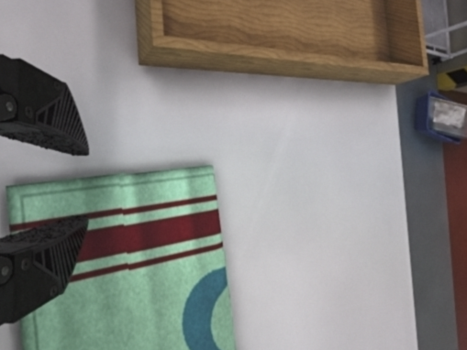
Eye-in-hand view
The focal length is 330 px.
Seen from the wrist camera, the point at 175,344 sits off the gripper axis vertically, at 11.4 centimetres down.
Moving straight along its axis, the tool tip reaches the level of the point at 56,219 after 1.4 centimetres.
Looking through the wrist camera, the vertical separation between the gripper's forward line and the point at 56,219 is 2.2 centimetres down.
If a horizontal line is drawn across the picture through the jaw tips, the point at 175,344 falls below it.
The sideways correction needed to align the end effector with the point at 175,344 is 5.0 centimetres to the right.
